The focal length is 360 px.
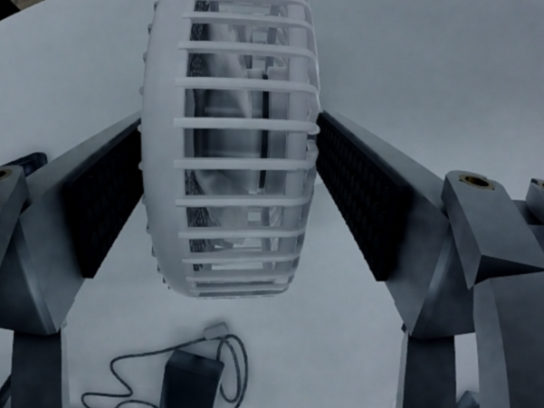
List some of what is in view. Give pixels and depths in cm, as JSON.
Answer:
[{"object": "small white desk fan", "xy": [241, 128], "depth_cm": 7.9}]

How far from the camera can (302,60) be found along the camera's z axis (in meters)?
0.081

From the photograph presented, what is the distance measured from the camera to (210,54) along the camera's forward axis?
4.44 inches

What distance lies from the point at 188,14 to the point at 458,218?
74mm

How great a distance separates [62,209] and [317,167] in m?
0.086

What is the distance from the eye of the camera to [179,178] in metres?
0.081

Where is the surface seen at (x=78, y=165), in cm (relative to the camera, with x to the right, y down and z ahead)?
(-3.6, -0.8, 6.1)

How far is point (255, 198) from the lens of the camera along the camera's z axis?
8.5 centimetres

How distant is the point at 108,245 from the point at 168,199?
1.9cm

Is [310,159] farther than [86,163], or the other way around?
[310,159]

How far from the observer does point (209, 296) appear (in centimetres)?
11.7

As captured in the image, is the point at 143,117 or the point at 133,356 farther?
the point at 133,356

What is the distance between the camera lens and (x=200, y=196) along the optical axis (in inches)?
3.30

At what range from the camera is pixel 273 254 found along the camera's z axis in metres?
0.096

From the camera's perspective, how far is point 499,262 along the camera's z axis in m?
0.028

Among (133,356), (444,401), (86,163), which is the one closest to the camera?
(444,401)

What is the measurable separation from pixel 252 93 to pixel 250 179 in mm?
31

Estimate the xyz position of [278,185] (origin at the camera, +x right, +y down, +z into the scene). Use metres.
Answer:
(0.002, -0.007, 0.131)
